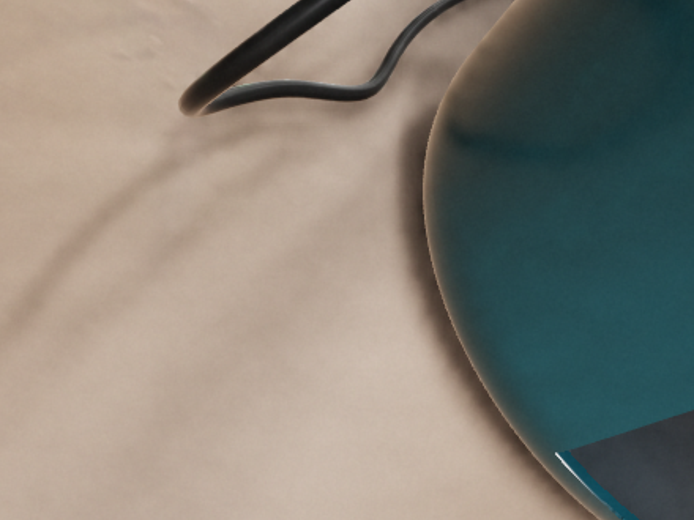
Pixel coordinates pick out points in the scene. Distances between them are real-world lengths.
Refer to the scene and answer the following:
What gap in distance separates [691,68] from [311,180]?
0.126 meters

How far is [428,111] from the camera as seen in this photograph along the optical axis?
26.7 cm

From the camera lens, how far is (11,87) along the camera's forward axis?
19.7cm

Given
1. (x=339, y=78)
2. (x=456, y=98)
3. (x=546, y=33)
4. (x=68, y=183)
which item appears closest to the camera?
(x=546, y=33)

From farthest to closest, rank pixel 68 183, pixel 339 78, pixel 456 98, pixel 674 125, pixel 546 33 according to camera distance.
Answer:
pixel 339 78, pixel 456 98, pixel 68 183, pixel 546 33, pixel 674 125

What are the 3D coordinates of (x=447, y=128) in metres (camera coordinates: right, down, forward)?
(0.031, -0.041, 0.211)

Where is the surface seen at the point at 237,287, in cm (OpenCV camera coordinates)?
(-3.1, 0.8, 19.7)

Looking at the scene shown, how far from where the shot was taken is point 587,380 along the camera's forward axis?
164 mm

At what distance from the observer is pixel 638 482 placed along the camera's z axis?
0.191 meters

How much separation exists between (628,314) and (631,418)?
0.027 m

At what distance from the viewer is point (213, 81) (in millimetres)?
145

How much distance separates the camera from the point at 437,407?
8.07 inches

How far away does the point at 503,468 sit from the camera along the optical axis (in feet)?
0.671

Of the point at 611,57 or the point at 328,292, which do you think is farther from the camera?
the point at 328,292

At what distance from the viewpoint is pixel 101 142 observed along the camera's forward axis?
0.201m

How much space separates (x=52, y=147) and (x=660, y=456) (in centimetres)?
19.6

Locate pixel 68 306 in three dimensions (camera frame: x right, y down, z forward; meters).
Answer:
(-0.069, 0.011, 0.175)

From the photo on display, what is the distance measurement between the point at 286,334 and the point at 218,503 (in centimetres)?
4.8

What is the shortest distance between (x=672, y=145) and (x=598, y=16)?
3.9cm

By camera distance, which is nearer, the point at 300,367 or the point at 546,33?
the point at 546,33

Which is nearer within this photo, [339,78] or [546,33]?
[546,33]

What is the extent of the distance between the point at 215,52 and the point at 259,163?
0.046 metres

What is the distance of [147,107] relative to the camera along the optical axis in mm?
213
